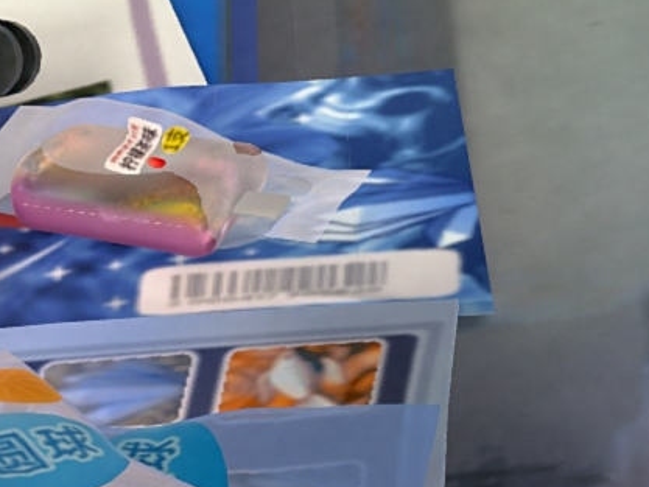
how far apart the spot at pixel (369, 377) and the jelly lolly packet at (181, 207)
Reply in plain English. That's roughly 8.6cm.
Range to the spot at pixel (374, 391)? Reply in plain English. 63.6cm, roughly.
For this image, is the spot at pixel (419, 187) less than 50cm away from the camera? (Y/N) N
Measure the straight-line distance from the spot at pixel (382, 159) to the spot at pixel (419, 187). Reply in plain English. 1.6cm
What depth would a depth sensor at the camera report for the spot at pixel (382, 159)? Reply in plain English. About 73.7cm.
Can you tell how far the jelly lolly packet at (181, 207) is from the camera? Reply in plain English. About 70.6cm from the camera.
